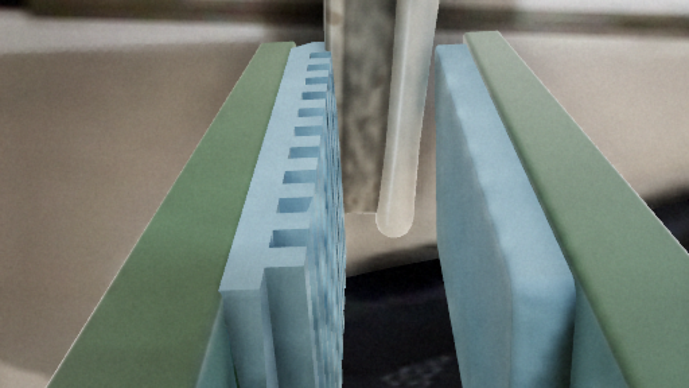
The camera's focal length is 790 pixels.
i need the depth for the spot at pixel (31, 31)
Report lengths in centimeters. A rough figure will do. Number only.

9

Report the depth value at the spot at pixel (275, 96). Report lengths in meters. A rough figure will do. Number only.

0.06

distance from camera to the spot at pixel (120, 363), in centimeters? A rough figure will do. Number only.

3

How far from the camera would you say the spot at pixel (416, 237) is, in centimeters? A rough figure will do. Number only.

12

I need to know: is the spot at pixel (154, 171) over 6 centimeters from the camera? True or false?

True.

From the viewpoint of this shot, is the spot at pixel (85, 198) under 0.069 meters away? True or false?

False.

